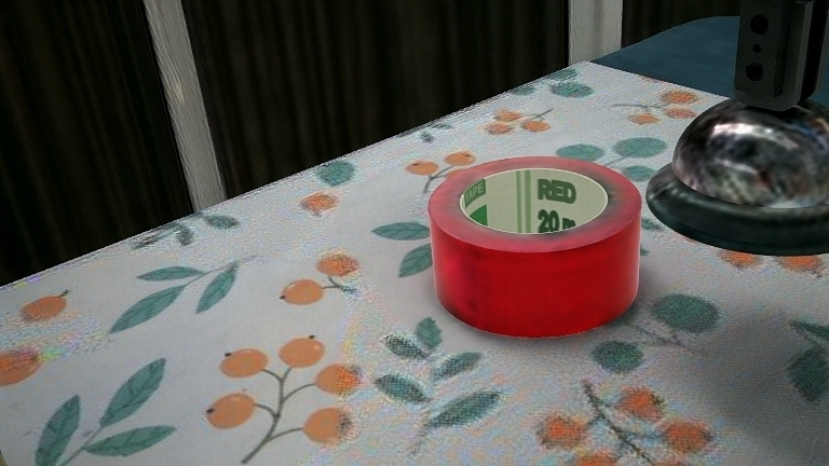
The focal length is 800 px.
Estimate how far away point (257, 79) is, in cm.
93.0
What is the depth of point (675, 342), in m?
0.343
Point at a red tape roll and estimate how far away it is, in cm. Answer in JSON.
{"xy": [579, 227], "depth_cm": 34.8}
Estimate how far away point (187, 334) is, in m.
0.380
